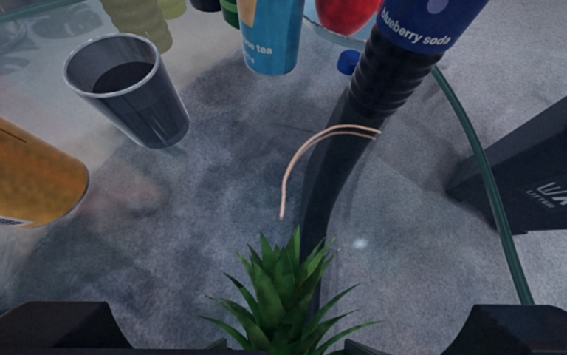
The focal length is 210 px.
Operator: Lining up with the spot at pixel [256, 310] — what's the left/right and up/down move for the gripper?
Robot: 19 mm left / 19 mm up
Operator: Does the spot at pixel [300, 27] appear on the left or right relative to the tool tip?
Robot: Right
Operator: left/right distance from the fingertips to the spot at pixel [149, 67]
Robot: 112 mm left
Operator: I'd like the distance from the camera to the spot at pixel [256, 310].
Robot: Roughly 135 mm
